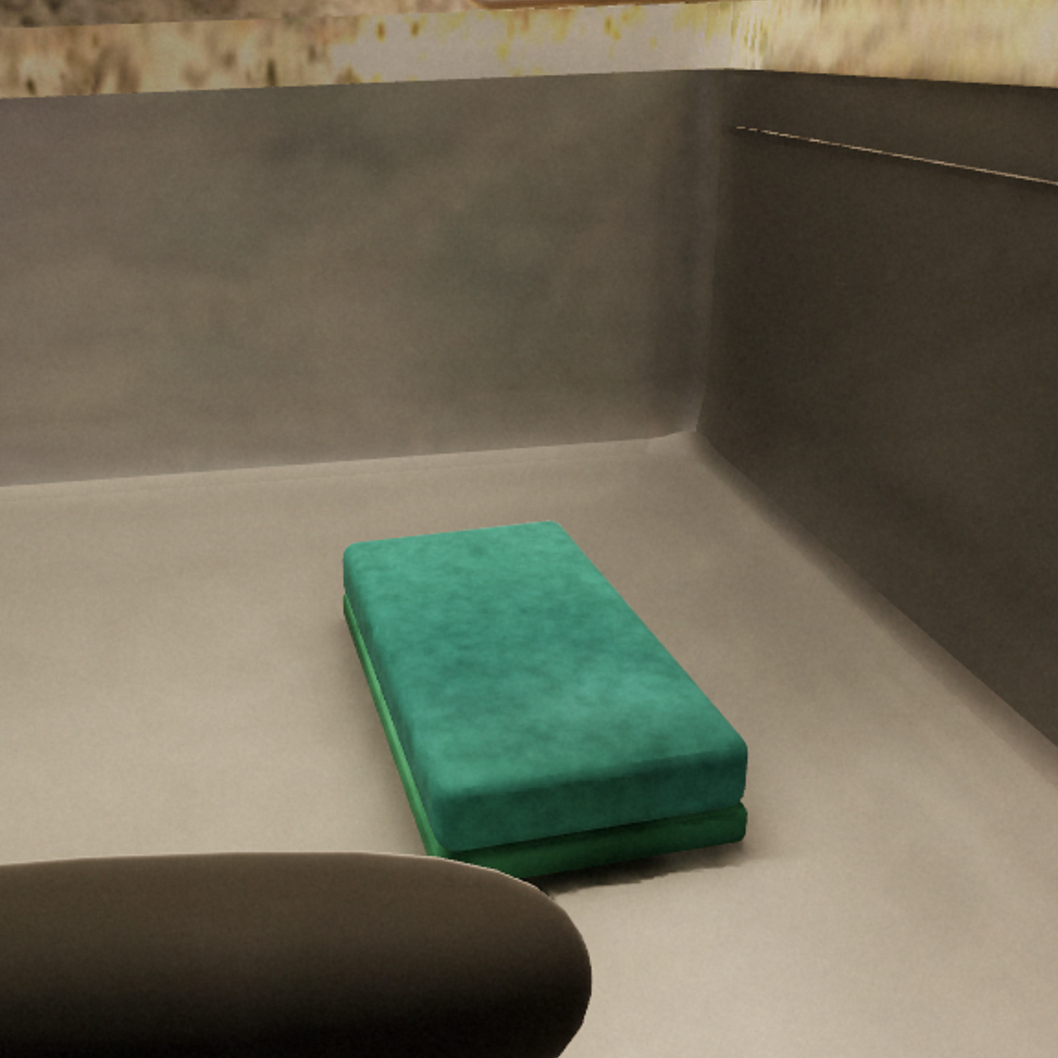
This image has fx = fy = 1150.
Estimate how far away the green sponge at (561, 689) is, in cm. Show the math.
Real size: about 6.2 cm
Edge pixels: (380, 720), (682, 669)
Size in pixels = sqrt((682 - 380)^2 + (720 - 669)^2) = 306 px
Depth = focal length * real size / size in pixels = 1150 * 6.2 / 306 = 23.3 cm
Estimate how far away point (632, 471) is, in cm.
38.3
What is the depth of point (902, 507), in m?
0.289
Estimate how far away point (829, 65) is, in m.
0.305
